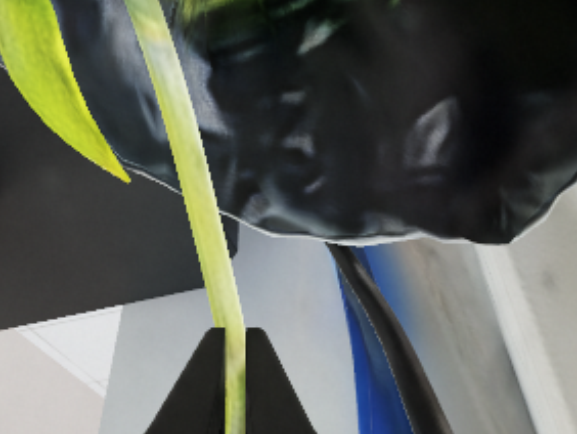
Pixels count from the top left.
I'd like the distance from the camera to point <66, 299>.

Looks like 32.2 in.

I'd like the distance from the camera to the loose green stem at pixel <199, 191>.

Looks like 3.9 in.

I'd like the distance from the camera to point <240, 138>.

Looks like 12.6 in.

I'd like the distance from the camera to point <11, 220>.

Looks like 26.8 in.

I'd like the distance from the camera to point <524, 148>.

Looks like 10.6 in.

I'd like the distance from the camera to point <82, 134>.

Looks like 3.9 in.

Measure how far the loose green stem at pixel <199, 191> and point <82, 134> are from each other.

Roughly 0.9 in.

